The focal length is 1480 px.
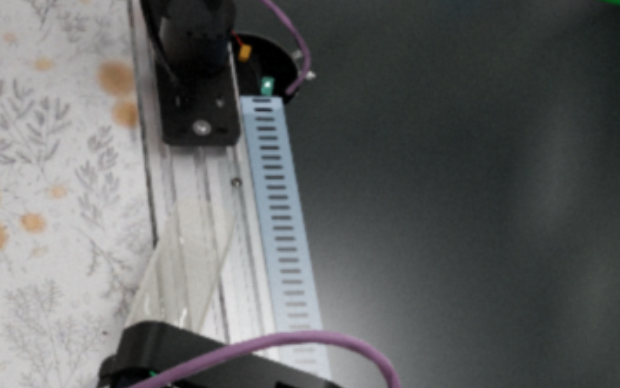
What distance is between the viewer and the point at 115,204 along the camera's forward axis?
1.251 meters

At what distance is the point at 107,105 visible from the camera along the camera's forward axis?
1.313 meters

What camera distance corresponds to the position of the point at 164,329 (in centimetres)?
68.9

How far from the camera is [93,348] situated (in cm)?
116.3

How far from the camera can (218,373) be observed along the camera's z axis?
0.686 meters

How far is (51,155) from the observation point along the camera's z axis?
1267 mm

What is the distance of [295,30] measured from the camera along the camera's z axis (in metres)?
1.381

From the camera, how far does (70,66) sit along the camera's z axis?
133.1 centimetres

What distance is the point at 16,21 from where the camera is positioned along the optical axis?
1.349m
